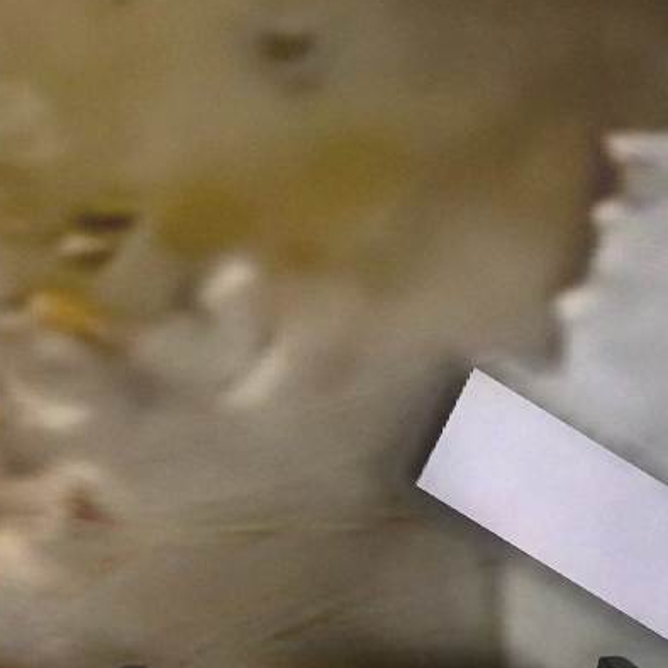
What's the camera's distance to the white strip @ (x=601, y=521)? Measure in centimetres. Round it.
Estimated at 12 cm.
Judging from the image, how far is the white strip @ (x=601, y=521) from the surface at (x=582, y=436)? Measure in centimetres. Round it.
Just about 1 cm.
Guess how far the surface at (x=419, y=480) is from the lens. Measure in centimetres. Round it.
Estimated at 12 cm.
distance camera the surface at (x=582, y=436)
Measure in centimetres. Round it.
About 12 cm from the camera.
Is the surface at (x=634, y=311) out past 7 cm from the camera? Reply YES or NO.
YES.
